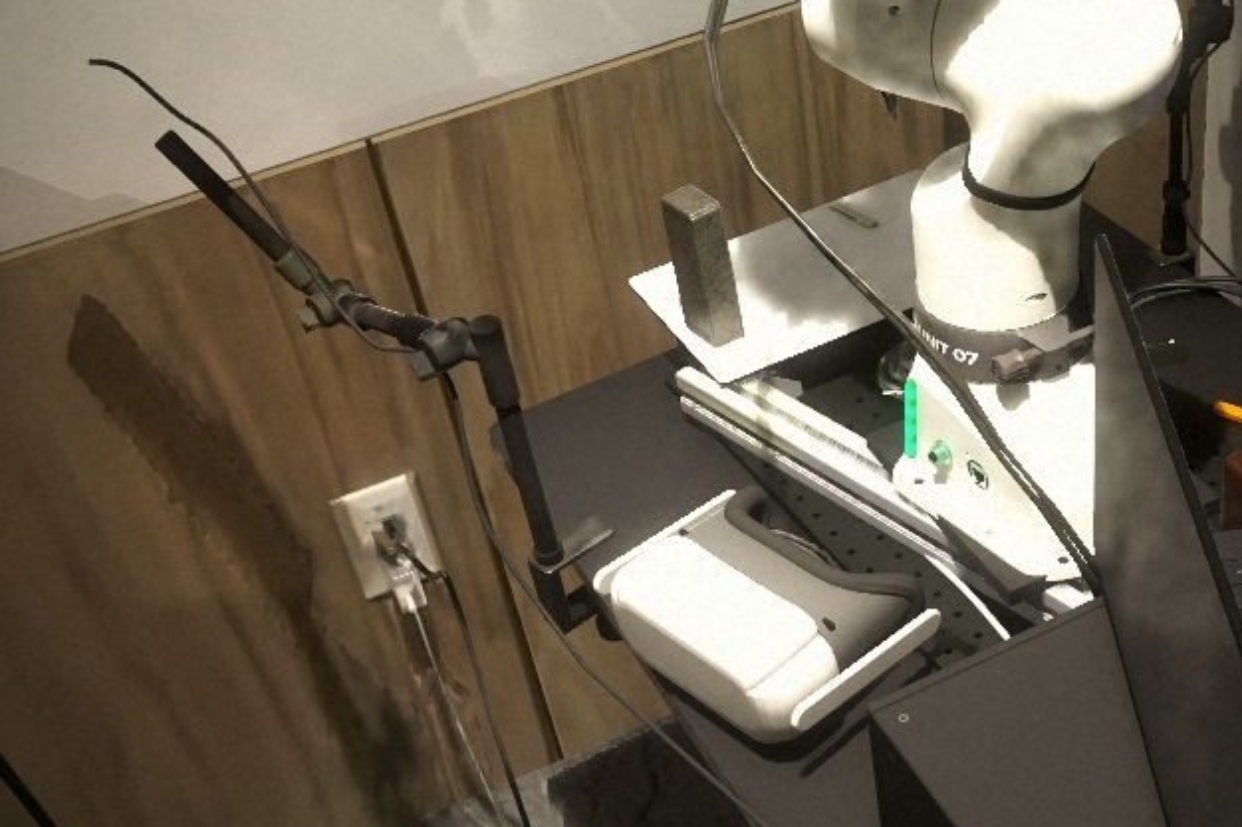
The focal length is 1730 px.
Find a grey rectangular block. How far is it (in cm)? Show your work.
Location: (699, 254)
Endpoints: (686, 184), (718, 346)
Apparent size = √((718 − 686)² + (346 − 184)²) = 165 px
Real size ≈ 13.4 cm
Depth = focal length × real size ÷ apparent size = 1730 × 13.4 ÷ 165 = 140.5 cm
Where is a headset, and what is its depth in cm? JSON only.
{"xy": [677, 603], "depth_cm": 114.3}
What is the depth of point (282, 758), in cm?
198.2
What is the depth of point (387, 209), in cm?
164.7
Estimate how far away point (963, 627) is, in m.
1.20
